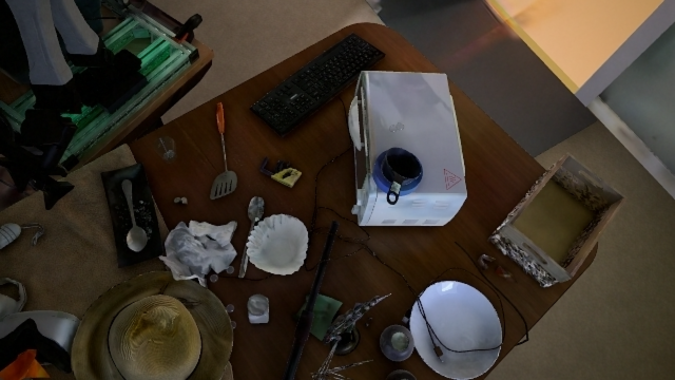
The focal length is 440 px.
<question>Need depth of the white plate at 465,330 from the camera. In cm, please. Roughly is fine.</question>
<answer>106</answer>
<question>Tell me the distance between the camera and the white vr controller at 6,236. In cm, please. Roughly is fine.</question>
<answer>100</answer>
<question>how far apart point 181,2 and the white vr controller at 6,236
In cm, please. Roughly is fine.</question>
<answer>180</answer>
<question>Does the long black pole at 301,335 sit beyond the 200 centimeters mark from the camera? Return a boolean.</question>
<answer>False</answer>
